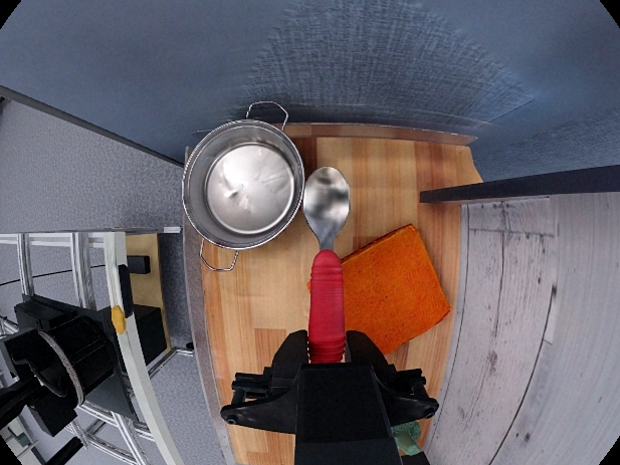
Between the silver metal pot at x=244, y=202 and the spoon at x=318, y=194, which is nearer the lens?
the spoon
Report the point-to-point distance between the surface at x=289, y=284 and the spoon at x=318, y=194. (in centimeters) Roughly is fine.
10 centimeters
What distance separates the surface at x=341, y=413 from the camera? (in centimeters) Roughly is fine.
6 centimeters
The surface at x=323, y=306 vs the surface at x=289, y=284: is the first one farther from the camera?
no
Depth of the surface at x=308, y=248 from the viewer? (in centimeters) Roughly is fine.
22 centimeters
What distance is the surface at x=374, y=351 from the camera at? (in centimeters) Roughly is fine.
13 centimeters
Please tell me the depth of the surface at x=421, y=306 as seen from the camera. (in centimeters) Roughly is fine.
21 centimeters
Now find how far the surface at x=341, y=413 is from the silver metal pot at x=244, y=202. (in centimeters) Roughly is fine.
19 centimeters
